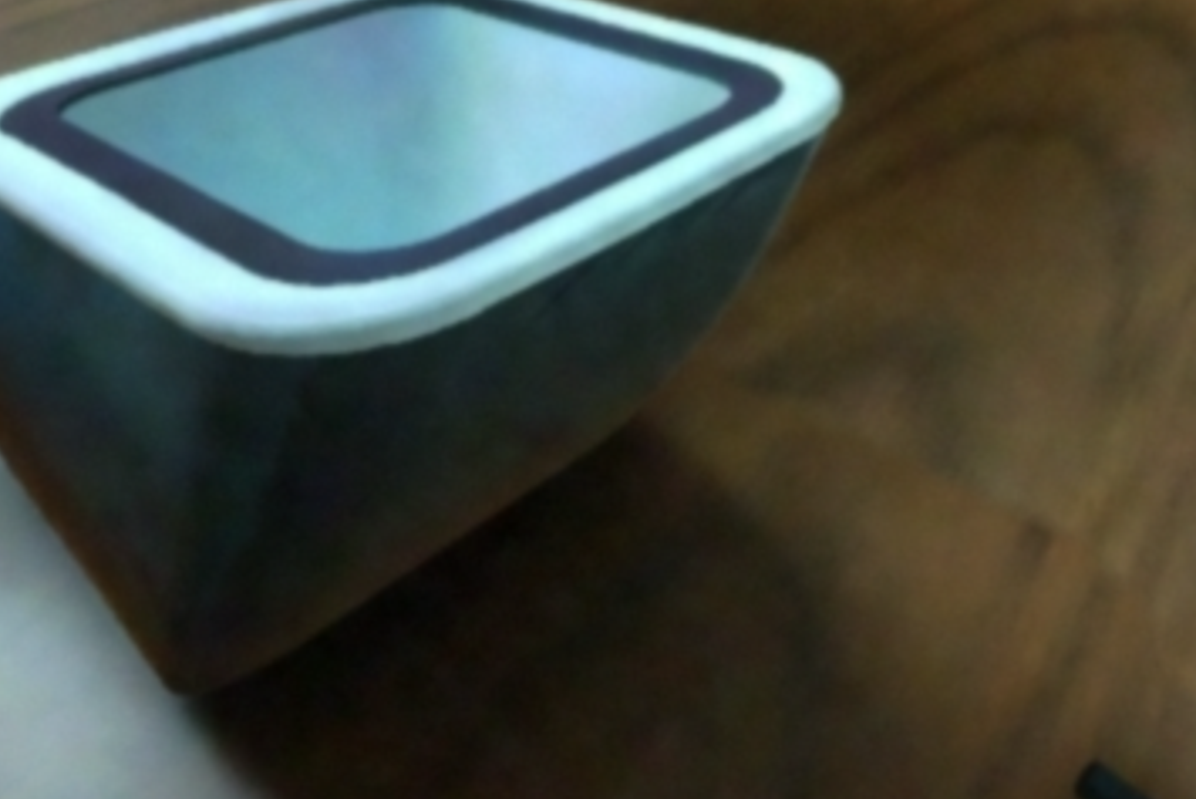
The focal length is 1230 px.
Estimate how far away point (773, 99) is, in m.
0.15
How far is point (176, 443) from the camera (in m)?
0.12
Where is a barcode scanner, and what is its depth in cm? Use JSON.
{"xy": [197, 419], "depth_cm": 11.8}
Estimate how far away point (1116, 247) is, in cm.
30.1
